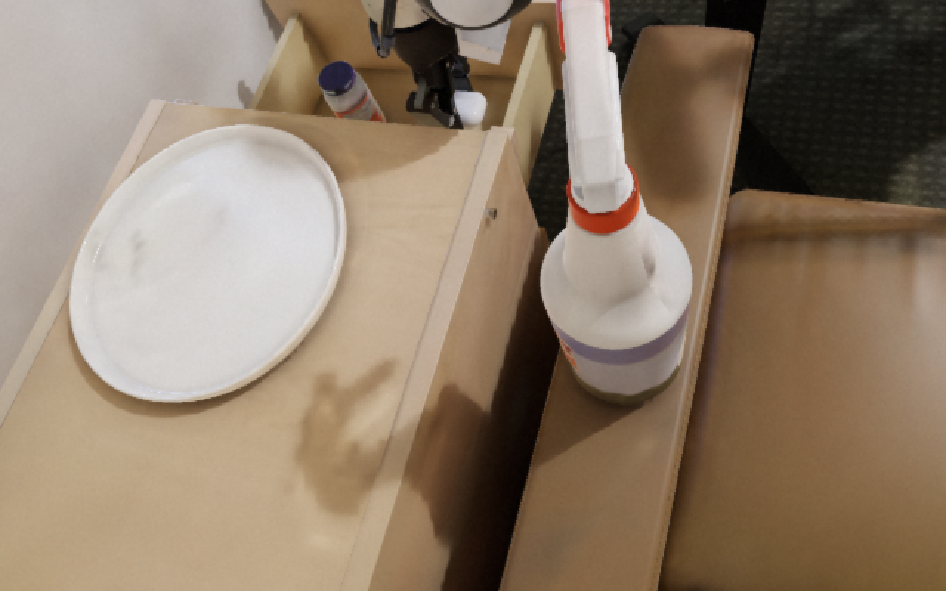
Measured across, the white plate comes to 26.5 cm.
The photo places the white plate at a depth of 59.5 cm.
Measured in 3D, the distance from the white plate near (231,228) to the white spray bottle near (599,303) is 37.8 cm.
